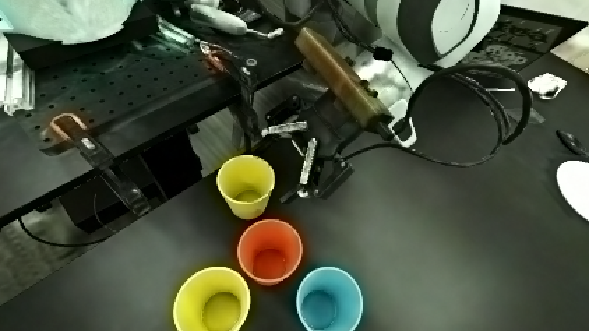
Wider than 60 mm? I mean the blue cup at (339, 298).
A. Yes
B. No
A
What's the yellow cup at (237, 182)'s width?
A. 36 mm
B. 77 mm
B
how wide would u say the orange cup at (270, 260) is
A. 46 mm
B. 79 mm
B
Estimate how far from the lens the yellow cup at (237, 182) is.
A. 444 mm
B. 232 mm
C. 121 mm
A
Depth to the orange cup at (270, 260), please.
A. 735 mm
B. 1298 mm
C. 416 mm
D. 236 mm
C
